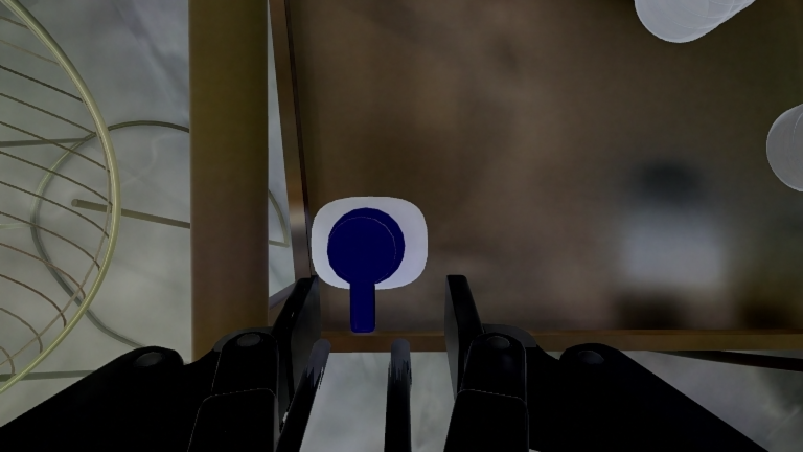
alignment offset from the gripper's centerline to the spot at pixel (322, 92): left 5cm, up 6cm
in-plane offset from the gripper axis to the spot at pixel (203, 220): left 6cm, up 2cm
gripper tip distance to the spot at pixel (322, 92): 21cm
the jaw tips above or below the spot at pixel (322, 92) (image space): below
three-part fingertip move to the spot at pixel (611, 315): right 15cm, down 8cm, forward 15cm
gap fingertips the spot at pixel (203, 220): 7cm
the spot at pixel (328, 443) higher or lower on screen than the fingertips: lower
